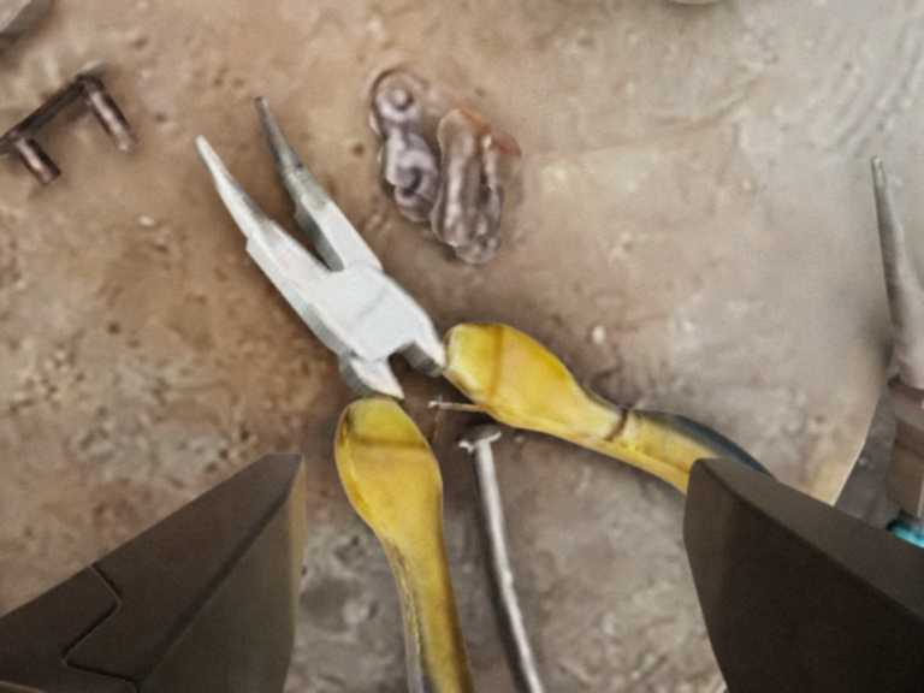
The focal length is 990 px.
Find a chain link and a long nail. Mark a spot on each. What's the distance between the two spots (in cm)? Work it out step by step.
Chain link: pixel (463, 144), depth ≈ 15.3 cm
Long nail: pixel (510, 611), depth ≈ 16.5 cm
Gap in the image plane ≈ 7.6 cm
Depth gap = 16.5 - 15.3 = 1.2 cm
Straight-line distance = √(gap in the image plane² + depth gap²) = √(7.6² + 1.2²) = 7.7 cm
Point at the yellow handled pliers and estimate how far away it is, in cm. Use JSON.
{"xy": [380, 492], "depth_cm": 14.1}
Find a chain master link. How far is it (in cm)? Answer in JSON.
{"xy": [102, 101], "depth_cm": 14.7}
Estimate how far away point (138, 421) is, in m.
0.158
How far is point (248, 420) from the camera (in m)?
0.160
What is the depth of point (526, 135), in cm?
16.1
